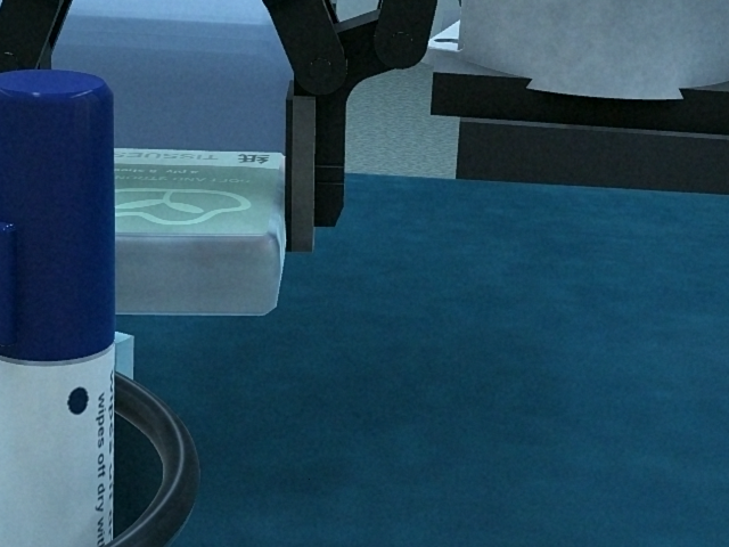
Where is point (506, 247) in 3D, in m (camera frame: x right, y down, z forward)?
(0.053, -0.010, 0.627)

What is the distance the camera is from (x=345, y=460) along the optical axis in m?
0.436

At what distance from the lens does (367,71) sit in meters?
0.381

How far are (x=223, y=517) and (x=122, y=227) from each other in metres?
0.080

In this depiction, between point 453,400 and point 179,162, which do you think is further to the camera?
point 453,400

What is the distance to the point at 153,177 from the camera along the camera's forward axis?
403mm

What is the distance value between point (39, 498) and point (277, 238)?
0.177 metres

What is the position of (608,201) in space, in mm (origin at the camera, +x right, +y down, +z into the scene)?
(102, -30, 700)

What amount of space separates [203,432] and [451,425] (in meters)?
0.069

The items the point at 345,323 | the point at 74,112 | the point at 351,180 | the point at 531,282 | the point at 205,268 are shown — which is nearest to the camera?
the point at 74,112

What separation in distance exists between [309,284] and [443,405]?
0.111 m

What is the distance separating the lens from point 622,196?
0.708 metres

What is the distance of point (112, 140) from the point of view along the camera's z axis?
0.188 metres

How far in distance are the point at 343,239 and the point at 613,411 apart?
0.175 metres

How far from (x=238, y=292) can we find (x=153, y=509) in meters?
0.182

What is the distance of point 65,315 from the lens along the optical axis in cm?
18.7

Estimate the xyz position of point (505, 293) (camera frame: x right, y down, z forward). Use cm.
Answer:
(4.8, 0.7, 57.6)

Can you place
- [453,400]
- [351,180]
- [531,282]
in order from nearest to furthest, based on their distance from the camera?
[453,400] → [531,282] → [351,180]

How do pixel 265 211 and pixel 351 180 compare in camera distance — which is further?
pixel 351 180

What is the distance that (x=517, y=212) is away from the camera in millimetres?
675

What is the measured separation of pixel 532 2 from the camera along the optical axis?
2.755ft

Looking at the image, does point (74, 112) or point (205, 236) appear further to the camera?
point (205, 236)

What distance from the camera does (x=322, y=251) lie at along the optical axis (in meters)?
0.611
